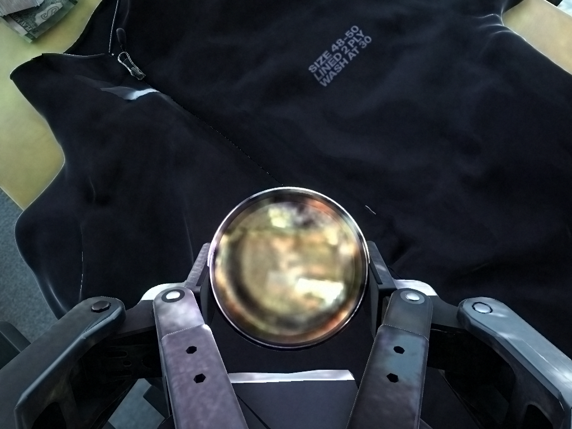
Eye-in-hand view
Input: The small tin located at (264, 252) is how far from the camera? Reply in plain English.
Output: 5.3 in, roughly.
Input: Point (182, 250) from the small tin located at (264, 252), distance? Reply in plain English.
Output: That's roughly 6.1 in.
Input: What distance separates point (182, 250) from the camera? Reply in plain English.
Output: Its depth is about 10.7 in.
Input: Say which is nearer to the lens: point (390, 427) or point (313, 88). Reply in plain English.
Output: Point (390, 427).
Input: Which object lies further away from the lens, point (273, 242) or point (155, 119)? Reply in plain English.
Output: Probably point (155, 119).
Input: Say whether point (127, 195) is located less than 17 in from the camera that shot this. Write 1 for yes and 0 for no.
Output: 1
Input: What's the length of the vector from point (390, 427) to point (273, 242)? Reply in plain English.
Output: It comes to 3.1 in.
